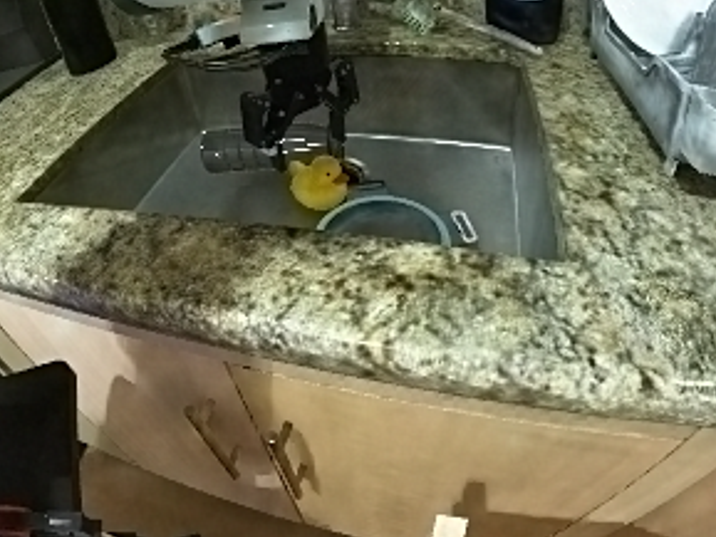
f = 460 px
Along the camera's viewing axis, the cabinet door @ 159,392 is 0.489 m out.
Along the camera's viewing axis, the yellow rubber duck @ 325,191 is 0.560 m out.
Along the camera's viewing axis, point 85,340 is 0.444 m out.
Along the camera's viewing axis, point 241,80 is 0.671 m out.
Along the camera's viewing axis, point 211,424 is 0.519 m out.
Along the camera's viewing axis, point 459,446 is 0.390 m out.
